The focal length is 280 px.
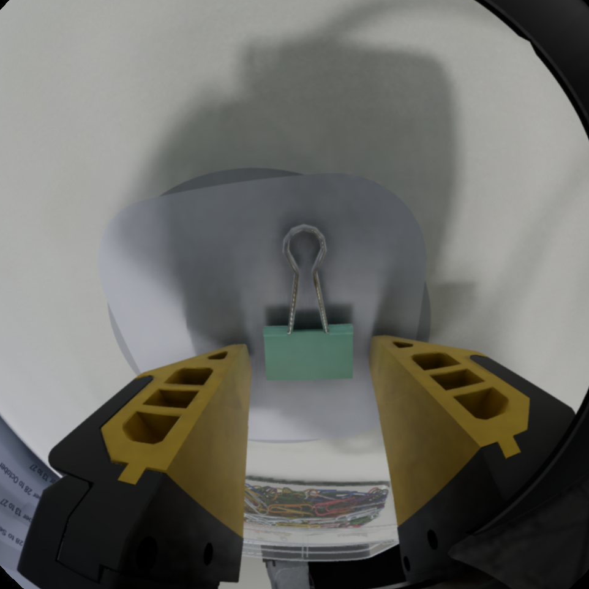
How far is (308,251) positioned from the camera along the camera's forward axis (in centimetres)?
8.1

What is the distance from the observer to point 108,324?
0.10 metres

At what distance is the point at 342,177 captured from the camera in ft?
0.23

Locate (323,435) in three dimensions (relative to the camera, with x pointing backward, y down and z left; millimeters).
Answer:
(-126, 70, -14)

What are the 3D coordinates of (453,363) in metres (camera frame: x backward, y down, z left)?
(-0.065, 0.019, -0.043)

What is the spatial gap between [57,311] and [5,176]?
69 mm

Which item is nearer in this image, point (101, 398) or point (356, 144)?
point (356, 144)

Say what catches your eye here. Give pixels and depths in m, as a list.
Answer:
- mint green binder clip [285, 350]: 0.089 m

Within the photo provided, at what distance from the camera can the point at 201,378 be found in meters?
0.07

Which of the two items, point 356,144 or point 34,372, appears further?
point 34,372

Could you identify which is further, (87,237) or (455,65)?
(87,237)

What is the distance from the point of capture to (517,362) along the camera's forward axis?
102 millimetres

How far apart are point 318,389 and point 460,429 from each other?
0.244 feet

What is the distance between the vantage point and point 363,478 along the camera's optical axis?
0.15m

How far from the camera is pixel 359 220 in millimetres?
76

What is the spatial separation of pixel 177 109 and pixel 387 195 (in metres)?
0.07

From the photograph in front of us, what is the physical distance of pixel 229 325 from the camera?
96 mm
